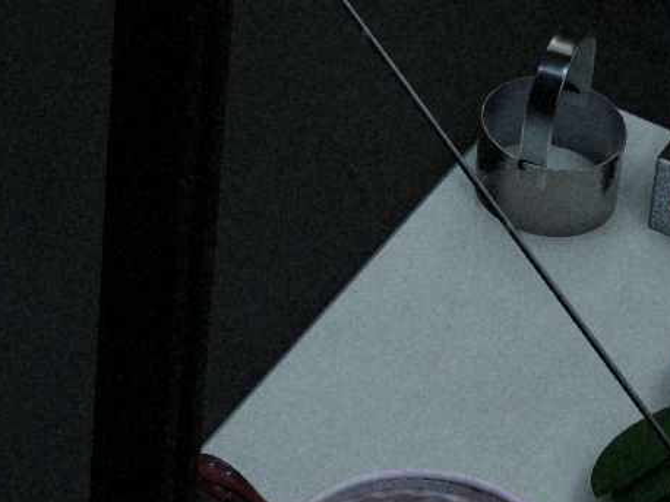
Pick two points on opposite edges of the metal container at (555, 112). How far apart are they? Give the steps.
True size ≈ 8.2 cm
Endpoints: (537, 235), (568, 26)
Size in the image = √((568 - 537)² + (235 - 26)²) = 211 px
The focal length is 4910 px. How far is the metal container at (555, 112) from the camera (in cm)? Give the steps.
Distance = focal length × true size / size in the image = 4910 × 8.2 / 211 = 190.8 cm
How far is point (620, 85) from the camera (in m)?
1.970
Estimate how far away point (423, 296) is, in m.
1.857
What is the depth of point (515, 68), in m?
1.970
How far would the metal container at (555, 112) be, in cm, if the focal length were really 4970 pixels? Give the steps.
Distance = focal length × true size / size in the image = 4970 × 8.2 / 211 = 193.1 cm
